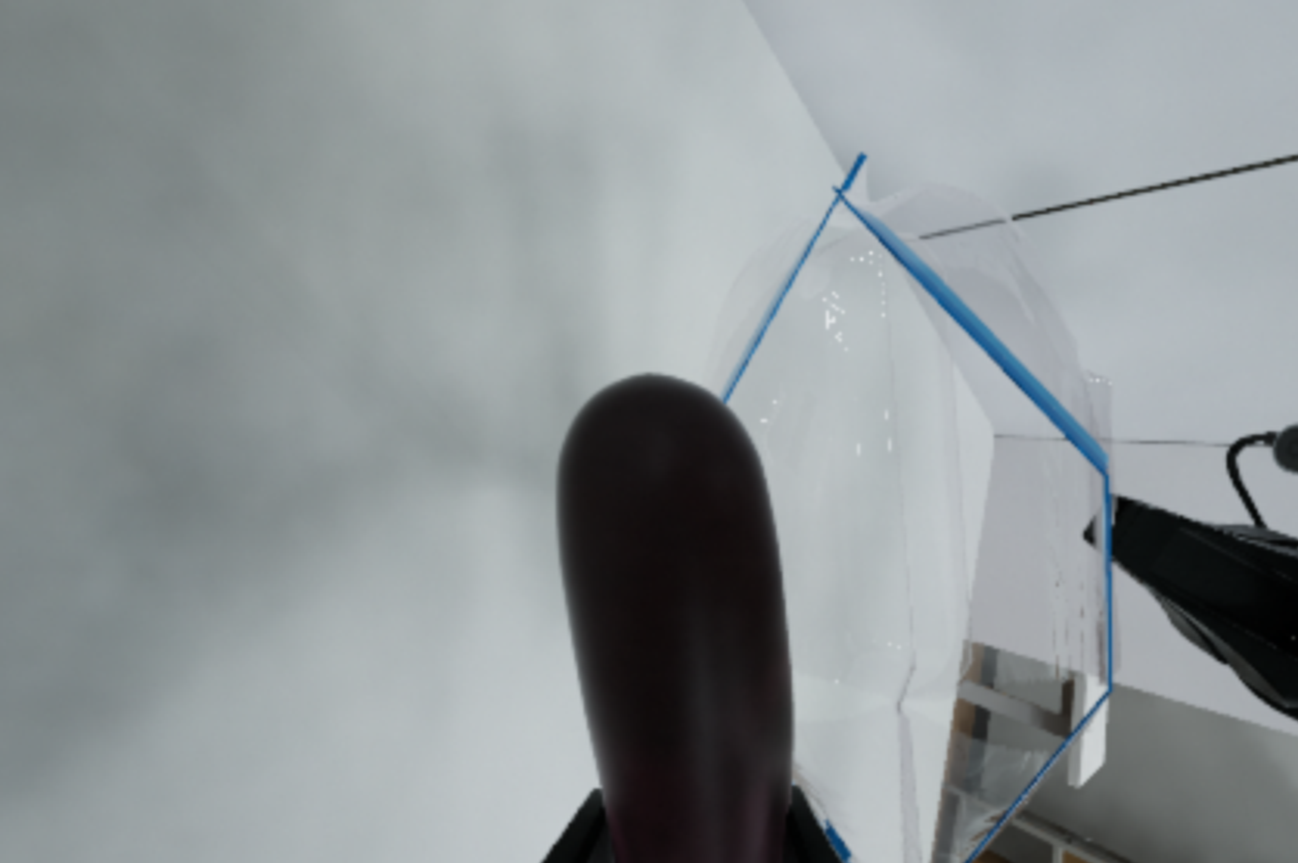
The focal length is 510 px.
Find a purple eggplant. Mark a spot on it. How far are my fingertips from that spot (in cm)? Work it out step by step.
Where the fingertips would meet: at (696, 832), depth ≈ 11.8 cm
Purple eggplant: at (700, 535), depth ≈ 8.9 cm
Forward = object depth − fingertip depth = 8.9 − 11.8 = -2.9 cm
Right of the fingertips ≈ 0.2 cm
Down from the fingertips ≈ -7.7 cm
Straight-line distance = √(forward² + right² + down²) = √((-2.9)² + 0.2² + (-7.7)²) = 8.2 cm
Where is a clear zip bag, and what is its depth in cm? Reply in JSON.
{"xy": [920, 380], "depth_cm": 33.2}
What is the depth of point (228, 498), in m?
0.13
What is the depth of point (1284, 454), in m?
0.25
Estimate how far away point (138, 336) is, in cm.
12.1
